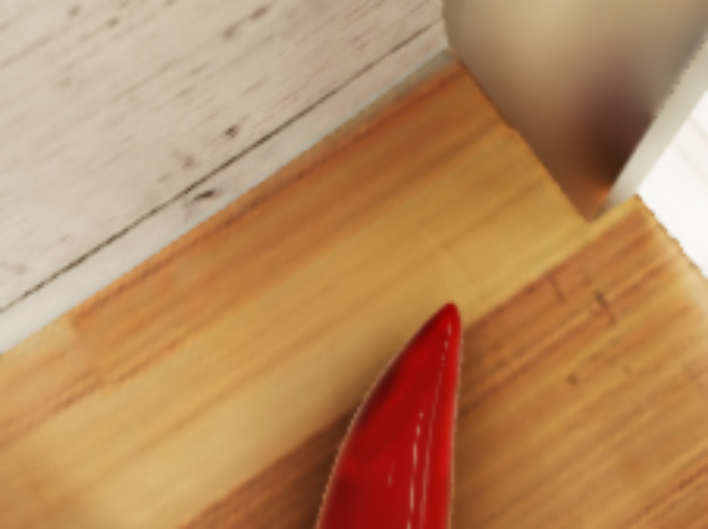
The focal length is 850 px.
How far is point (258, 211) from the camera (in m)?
0.179
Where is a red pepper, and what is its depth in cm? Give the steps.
Location: (402, 442)
Edge pixels: (316, 521), (450, 524)
Span in pixels = sqrt((450 - 316)^2 + (524 - 521)^2) = 134 px
Actual span ≈ 2.3 cm
Depth = focal length * actual span / span in pixels = 850 * 2.3 / 134 = 14.6 cm
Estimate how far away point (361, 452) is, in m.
0.145
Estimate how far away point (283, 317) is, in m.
0.174
